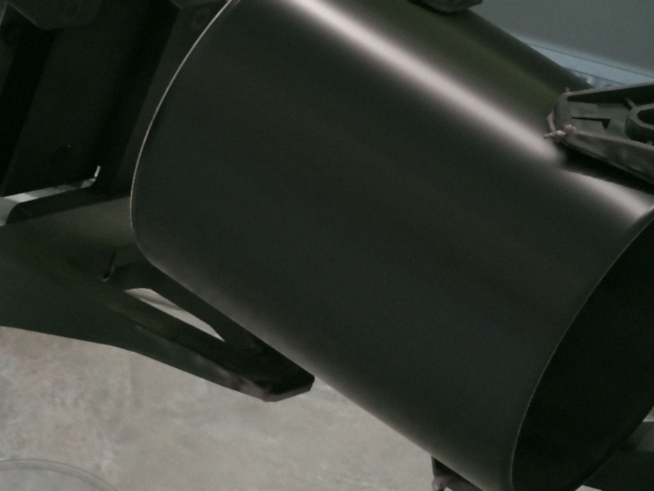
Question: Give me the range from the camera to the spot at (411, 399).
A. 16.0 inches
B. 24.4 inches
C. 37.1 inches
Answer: B. 24.4 inches

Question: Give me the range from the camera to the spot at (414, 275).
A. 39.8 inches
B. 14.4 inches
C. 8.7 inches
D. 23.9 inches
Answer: D. 23.9 inches

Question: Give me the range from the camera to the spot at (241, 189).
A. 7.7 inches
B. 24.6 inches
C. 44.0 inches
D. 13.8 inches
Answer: B. 24.6 inches

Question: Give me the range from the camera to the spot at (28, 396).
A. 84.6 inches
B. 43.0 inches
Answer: B. 43.0 inches

